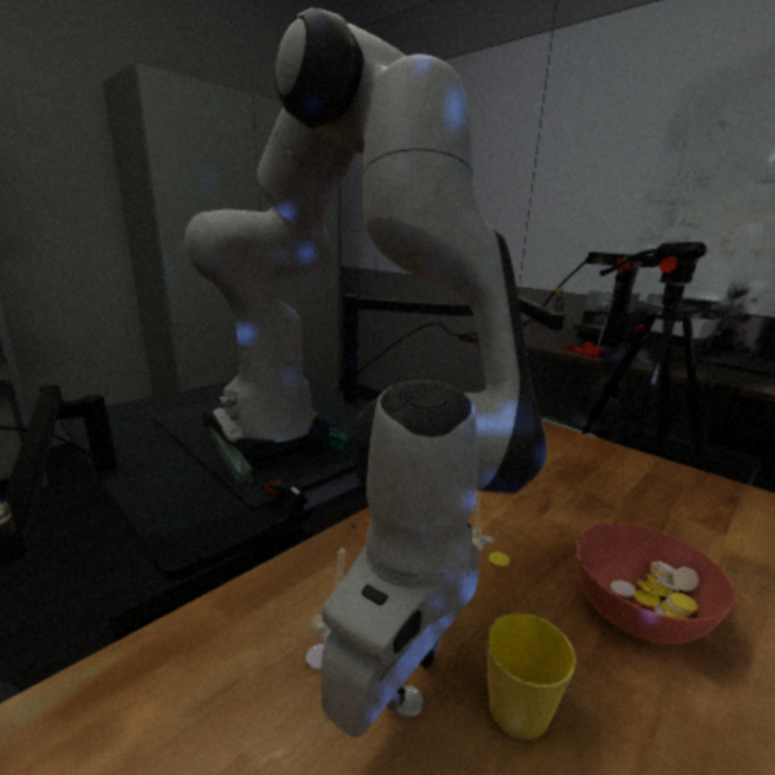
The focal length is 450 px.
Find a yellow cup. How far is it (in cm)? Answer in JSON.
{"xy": [523, 658], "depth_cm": 44.7}
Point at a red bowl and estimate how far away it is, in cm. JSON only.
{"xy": [611, 548], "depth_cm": 62.3}
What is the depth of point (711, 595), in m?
0.539
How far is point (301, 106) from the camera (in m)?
0.456
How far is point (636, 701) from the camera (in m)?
0.446
